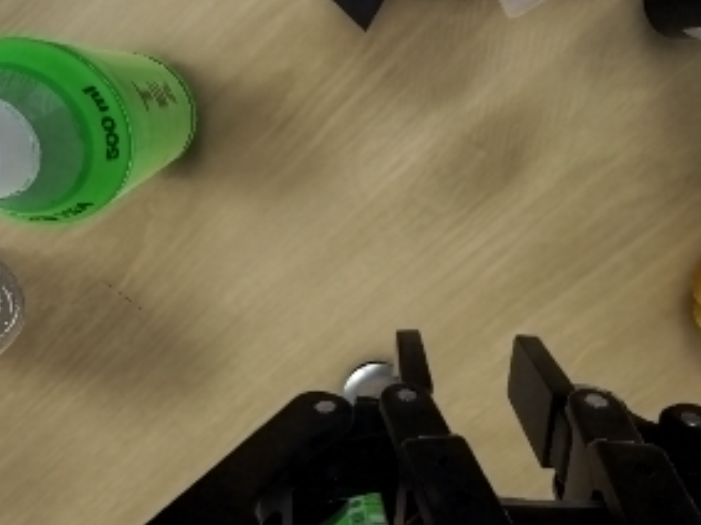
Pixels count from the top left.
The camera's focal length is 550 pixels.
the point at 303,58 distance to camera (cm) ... 34.5
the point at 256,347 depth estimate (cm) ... 40.3
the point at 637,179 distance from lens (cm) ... 39.1
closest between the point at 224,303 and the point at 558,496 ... point at 558,496
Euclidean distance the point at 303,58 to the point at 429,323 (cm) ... 20.5
